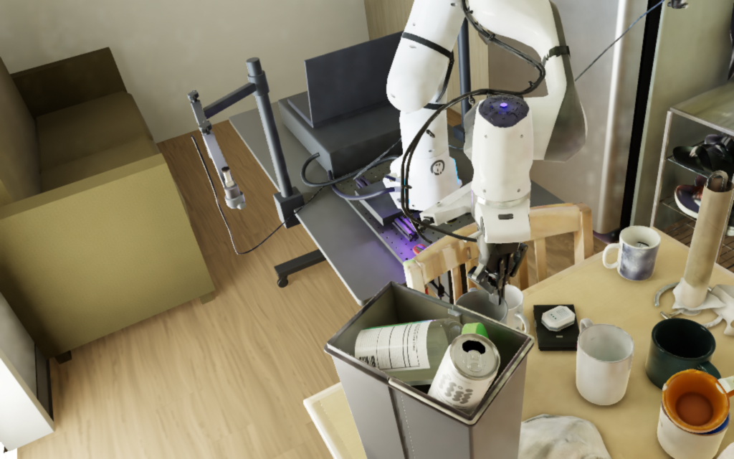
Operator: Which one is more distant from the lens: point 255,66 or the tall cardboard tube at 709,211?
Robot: point 255,66
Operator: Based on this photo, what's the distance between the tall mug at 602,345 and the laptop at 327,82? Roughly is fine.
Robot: 1.1 m
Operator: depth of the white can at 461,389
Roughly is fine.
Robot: 0.6 m
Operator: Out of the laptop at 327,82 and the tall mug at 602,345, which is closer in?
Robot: the tall mug
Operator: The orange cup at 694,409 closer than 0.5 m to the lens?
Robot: no
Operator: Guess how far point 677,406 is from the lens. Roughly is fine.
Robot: 1.0 m
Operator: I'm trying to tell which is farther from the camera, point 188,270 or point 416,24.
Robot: point 188,270
